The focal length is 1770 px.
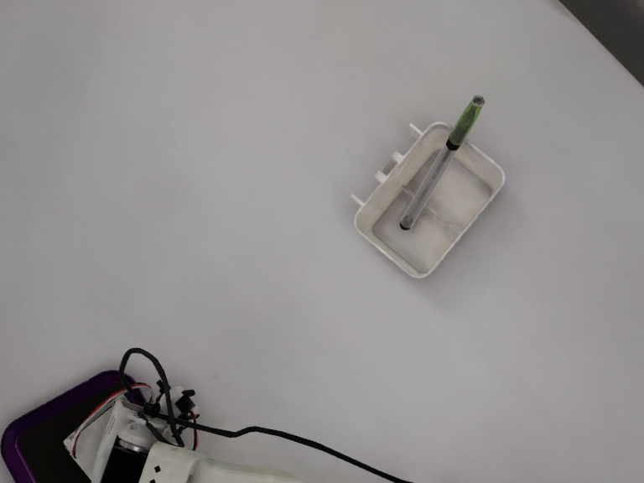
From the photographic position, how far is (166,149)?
1.24 m

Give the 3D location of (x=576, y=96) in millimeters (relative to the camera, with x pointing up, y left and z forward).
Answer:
(100, -176, 1219)

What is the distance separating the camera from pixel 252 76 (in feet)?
4.06

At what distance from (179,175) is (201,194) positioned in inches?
0.81

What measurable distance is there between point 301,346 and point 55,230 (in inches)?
7.54

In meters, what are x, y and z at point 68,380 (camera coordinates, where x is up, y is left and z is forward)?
(-0.097, 0.177, 1.235)

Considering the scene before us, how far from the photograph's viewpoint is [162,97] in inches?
48.90

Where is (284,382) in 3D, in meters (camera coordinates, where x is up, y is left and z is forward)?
(-0.098, 0.026, 1.224)

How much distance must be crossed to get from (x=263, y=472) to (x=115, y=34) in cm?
38.6

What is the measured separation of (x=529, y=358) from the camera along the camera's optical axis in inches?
47.69

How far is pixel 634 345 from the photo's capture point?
120.6cm

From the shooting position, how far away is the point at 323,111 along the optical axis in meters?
1.23

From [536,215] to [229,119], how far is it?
0.22 m

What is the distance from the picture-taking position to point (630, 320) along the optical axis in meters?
1.21

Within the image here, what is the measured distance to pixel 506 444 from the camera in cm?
120.9

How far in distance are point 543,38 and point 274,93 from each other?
0.19 m

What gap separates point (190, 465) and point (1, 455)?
0.28 metres

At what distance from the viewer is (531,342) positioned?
121.2 cm
